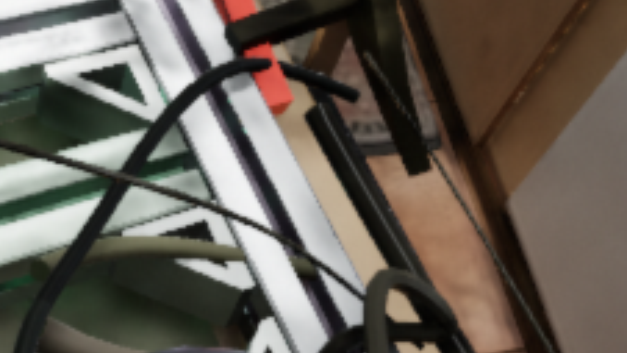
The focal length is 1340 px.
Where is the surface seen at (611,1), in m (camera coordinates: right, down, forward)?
(0.311, -0.182, 1.370)

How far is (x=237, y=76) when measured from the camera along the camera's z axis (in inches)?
21.36

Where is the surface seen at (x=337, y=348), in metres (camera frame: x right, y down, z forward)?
(0.008, 0.059, 0.465)

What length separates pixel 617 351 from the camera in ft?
4.58

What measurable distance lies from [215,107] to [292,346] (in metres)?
0.11

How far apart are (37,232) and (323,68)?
0.17 m

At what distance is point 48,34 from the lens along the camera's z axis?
53.0 centimetres

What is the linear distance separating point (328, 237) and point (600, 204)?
36.49 inches

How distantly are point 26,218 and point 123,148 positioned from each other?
0.04 metres

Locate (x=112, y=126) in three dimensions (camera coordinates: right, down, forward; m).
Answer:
(-0.079, -0.020, 0.536)

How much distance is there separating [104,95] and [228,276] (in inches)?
3.46

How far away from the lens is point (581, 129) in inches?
55.61

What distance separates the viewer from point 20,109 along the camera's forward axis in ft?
1.79

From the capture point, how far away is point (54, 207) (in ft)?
1.66

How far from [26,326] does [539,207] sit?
114.6cm

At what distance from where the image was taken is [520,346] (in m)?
1.60

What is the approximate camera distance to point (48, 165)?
1.643 ft

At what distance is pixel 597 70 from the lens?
1408 millimetres
